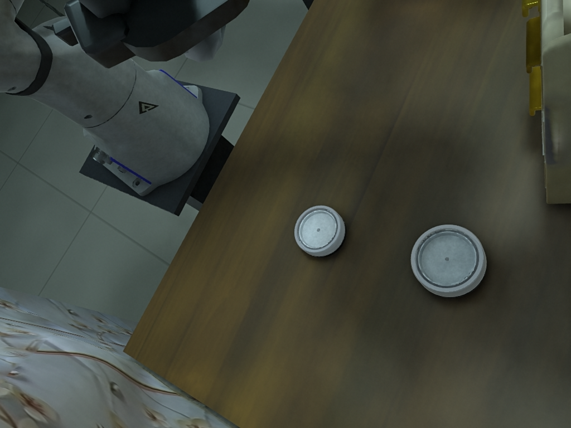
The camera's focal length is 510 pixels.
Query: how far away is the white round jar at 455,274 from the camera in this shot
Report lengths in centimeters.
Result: ~50.5 cm
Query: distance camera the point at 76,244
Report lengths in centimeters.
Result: ~190.1 cm
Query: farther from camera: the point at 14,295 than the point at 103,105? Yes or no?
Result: yes
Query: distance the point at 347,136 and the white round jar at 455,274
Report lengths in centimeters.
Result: ~23.0 cm
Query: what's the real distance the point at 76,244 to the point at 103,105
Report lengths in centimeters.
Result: ~142.6 cm
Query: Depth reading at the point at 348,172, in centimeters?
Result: ~62.6 cm
